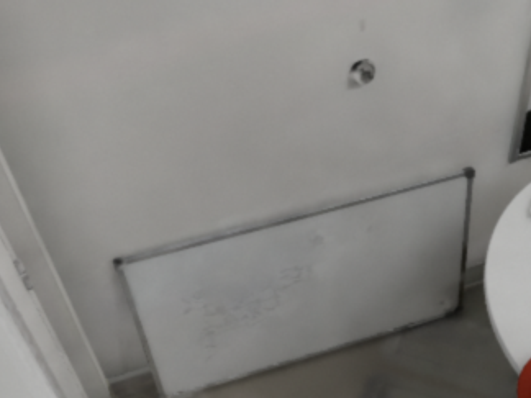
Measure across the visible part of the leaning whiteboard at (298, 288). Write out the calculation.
Physical size ≈ 97.5 cm
Endpoints: (137, 330), (467, 245)
Size in pixels = sqrt((467 - 137)^2 + (330 - 245)^2) = 341 px
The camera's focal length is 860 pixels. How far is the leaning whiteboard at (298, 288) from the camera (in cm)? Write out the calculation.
Depth = focal length * physical size / size in pixels = 860 * 97.5 / 341 = 245.9 cm
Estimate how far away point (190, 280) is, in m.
2.282
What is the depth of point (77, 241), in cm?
205.9
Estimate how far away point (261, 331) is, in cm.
252.3
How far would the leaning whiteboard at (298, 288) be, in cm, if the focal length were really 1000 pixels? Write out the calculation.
Depth = focal length * physical size / size in pixels = 1000 * 97.5 / 341 = 285.9 cm
